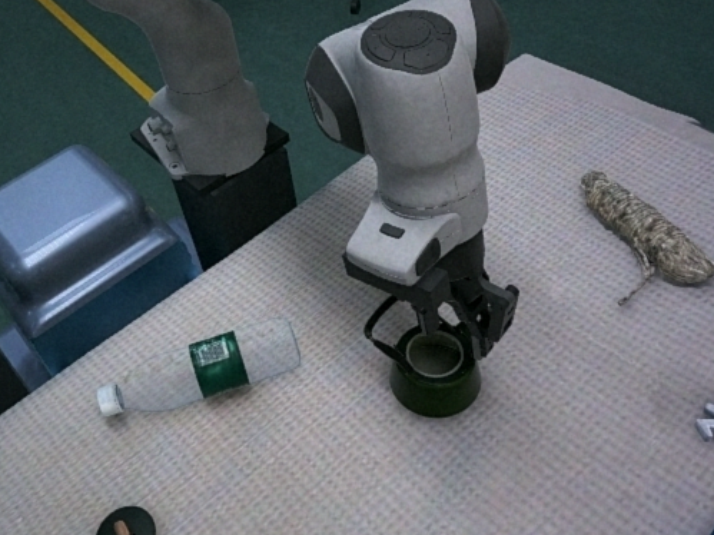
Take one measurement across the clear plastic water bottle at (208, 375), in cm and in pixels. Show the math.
True size ≈ 6.2 cm
Edges: (197, 341), (215, 395)
Size in pixels = √((215 − 197)² + (395 − 341)²) = 57 px
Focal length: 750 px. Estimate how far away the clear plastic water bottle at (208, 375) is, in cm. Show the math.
Distance from the camera = focal length × true size ÷ size in pixels = 750 × 6.2 ÷ 57 = 81.6 cm
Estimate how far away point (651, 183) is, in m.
0.979
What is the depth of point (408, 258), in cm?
58.4
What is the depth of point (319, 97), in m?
0.621
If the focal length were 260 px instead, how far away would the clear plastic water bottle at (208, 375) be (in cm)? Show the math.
Distance from the camera = focal length × true size ÷ size in pixels = 260 × 6.2 ÷ 57 = 28.3 cm
